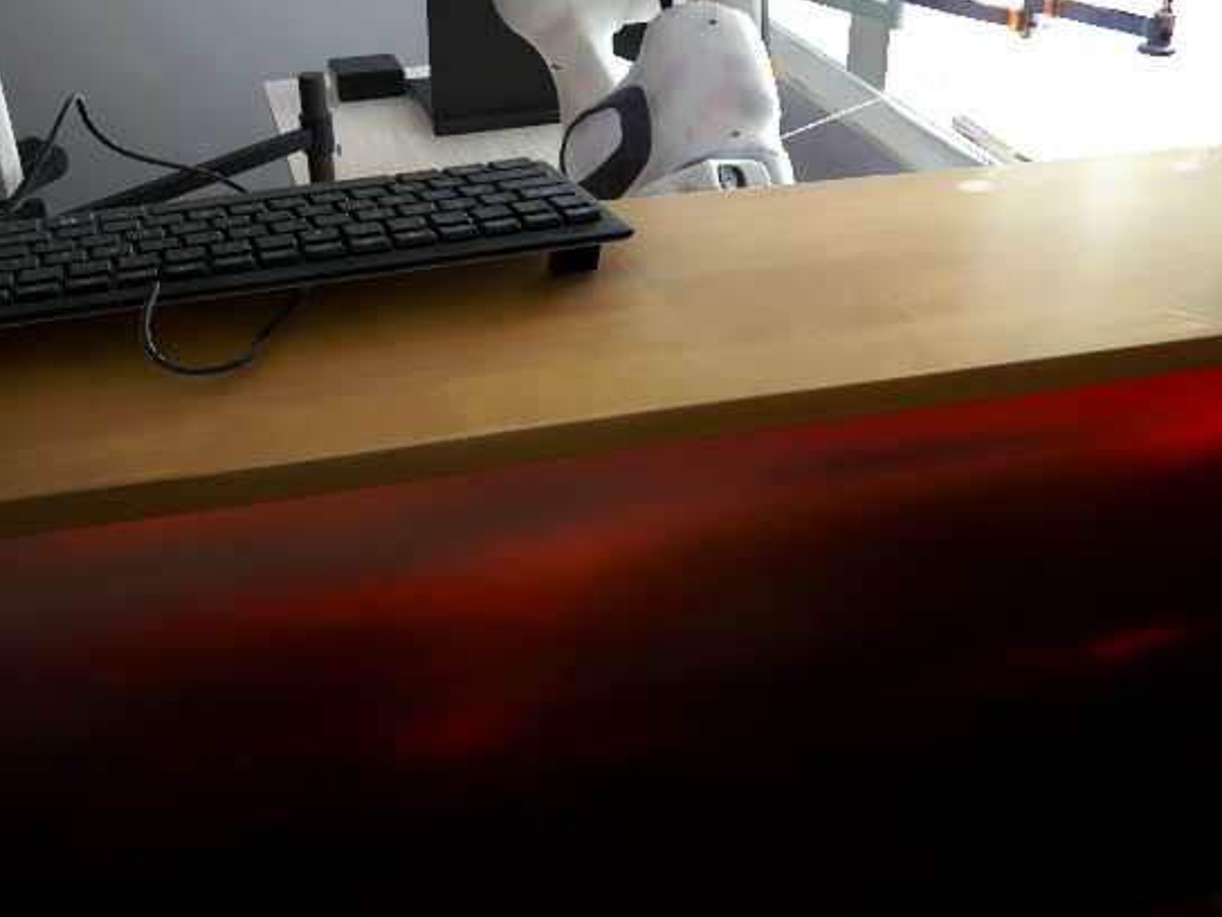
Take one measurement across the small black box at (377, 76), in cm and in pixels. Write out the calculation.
True size: about 12.9 cm
Edges: (330, 81), (406, 73)
Size in the image = sqrt((406 - 330)^2 + (81 - 73)^2) = 76 px
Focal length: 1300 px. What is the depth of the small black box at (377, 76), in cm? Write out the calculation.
Depth = focal length * true size / size in the image = 1300 * 12.9 / 76 = 220.7 cm
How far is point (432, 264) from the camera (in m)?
0.55
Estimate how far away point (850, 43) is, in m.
2.14
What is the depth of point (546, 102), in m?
2.11
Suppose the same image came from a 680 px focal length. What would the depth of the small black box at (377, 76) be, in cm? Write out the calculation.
Depth = focal length * true size / size in the image = 680 * 12.9 / 76 = 115.4 cm
